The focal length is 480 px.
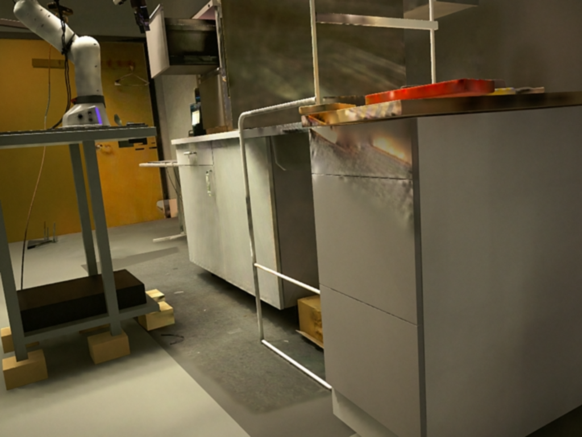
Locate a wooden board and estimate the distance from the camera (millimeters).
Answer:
(302, 108), 1182 millimeters

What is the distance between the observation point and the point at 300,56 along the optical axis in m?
1.87

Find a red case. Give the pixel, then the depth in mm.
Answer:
(437, 90), 933 mm

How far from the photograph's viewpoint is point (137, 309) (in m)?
2.04

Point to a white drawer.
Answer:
(199, 153)

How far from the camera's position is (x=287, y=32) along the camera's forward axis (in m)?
1.86

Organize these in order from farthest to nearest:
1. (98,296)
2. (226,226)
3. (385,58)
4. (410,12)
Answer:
(226,226), (410,12), (98,296), (385,58)

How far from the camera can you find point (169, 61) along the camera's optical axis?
2393 mm

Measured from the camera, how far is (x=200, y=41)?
248.2cm

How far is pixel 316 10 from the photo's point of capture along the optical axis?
1846 mm

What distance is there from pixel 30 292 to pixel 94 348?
0.44 metres

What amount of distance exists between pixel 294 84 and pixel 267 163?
330 mm

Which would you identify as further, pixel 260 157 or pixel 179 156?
pixel 179 156

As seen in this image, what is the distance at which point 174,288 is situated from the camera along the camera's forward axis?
290.2 centimetres

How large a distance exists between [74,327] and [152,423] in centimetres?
65.0

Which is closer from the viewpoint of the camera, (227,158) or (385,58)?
(385,58)

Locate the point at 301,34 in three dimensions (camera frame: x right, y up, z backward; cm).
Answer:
(4.1, 71.1, -185.9)

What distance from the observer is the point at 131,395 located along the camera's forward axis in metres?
1.66

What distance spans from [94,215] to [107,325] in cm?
69.3

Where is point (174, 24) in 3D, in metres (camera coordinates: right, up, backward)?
(-0.585, 0.977, -2.413)
